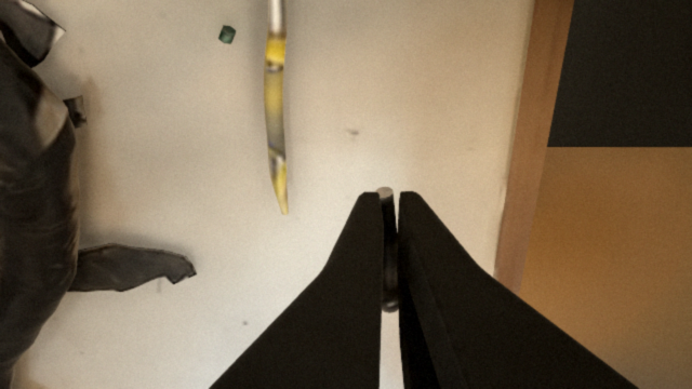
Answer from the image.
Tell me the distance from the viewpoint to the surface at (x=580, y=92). Around 852 millimeters.
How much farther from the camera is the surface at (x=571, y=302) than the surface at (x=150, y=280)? Around 1188 millimeters.
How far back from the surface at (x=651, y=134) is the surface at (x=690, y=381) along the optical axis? Around 686 millimeters.
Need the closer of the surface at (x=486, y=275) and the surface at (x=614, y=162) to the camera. The surface at (x=486, y=275).
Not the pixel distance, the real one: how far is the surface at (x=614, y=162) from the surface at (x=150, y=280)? Around 1098 millimeters.
